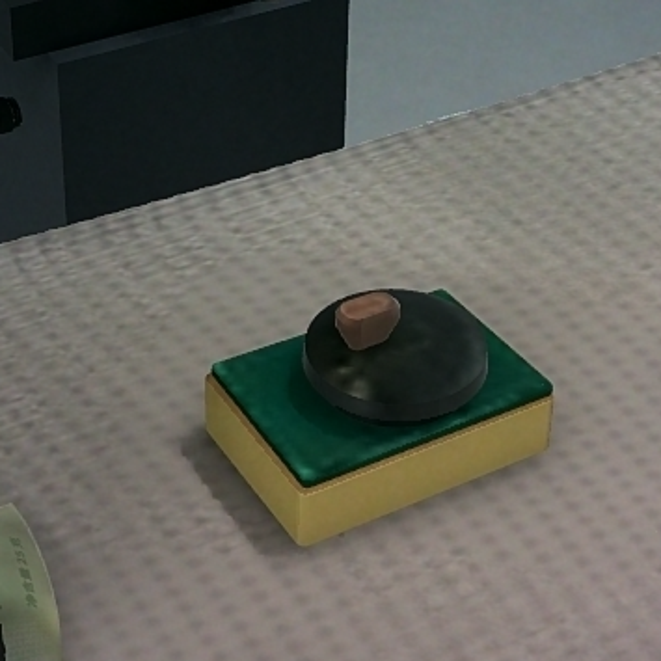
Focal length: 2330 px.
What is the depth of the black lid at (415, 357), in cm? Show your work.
Real size ~ 6.0 cm
Opposite edges: (303, 357), (487, 357)
Size in the image = 487 - 303 = 184 px
Distance from the camera = focal length * real size / size in the image = 2330 * 6.0 / 184 = 76.0 cm
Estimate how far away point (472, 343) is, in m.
0.773
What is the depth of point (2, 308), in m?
0.842
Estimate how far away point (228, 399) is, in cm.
77.5
